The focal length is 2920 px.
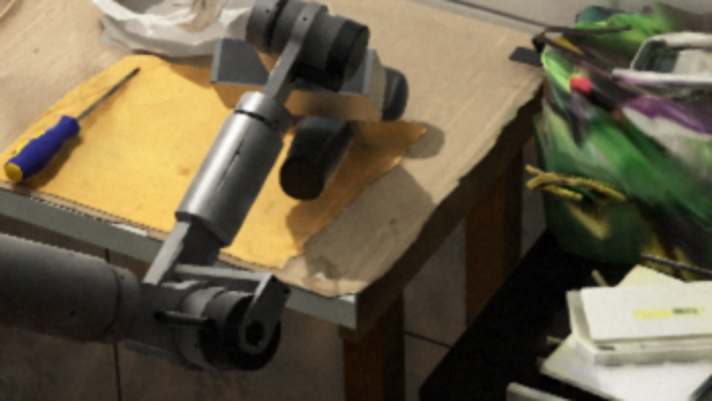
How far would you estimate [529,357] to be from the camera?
273.8cm

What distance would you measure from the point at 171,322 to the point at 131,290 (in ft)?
0.171

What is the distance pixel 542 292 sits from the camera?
2814mm

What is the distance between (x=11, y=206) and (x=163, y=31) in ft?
0.945

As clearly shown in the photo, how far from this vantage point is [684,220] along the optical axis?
2.782 m

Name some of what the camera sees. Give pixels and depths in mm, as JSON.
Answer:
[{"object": "white rectangular box", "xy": [710, 306], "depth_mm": 2722}, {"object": "white plastic bag", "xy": [222, 7], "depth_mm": 2908}, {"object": "shopping bag", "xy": [682, 104], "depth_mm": 2749}, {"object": "white rectangular panel", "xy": [654, 389], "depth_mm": 2660}]

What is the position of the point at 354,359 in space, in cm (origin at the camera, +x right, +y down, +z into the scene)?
(-0.1, 15.4, 283.8)

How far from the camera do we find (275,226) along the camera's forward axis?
8.770 ft

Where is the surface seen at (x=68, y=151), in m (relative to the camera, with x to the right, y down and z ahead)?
(-0.273, -0.046, 2.774)

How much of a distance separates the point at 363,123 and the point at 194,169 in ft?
0.558

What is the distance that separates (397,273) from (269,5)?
16.28 inches

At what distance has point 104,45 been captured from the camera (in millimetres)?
2919

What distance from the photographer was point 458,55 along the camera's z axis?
2889 mm

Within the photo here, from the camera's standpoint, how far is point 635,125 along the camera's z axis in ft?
9.010

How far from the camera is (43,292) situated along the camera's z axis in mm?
2144
